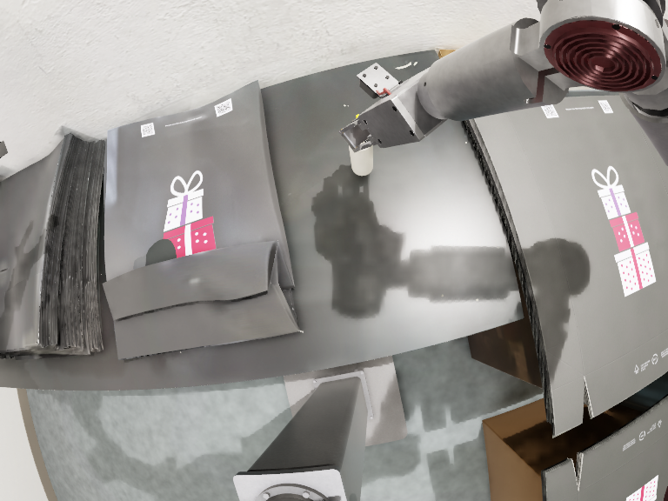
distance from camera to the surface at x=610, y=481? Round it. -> roughly 37 centimeters
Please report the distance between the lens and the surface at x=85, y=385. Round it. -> roughly 55 centimeters
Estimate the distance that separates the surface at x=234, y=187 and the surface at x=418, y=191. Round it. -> roughly 33 centimeters
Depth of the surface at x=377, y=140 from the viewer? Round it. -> roughly 30 centimeters
